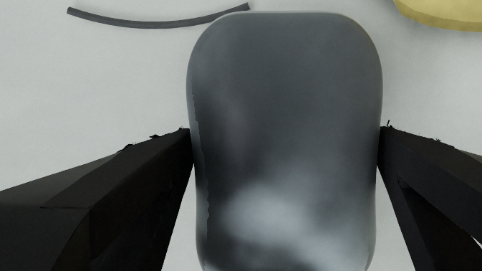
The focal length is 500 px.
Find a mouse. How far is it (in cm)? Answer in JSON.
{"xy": [277, 85], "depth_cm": 14.0}
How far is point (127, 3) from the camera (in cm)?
19.3
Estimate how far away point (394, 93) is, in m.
0.207
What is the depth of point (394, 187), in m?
0.147
